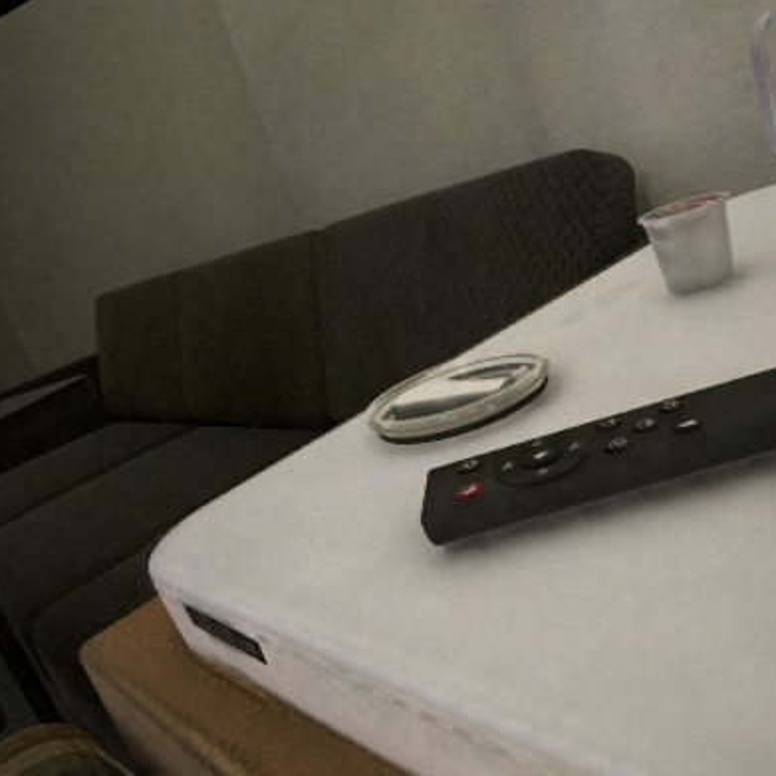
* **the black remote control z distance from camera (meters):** 0.212
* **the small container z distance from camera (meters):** 0.402
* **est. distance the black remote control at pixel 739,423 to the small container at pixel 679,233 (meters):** 0.214
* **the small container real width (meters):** 0.040
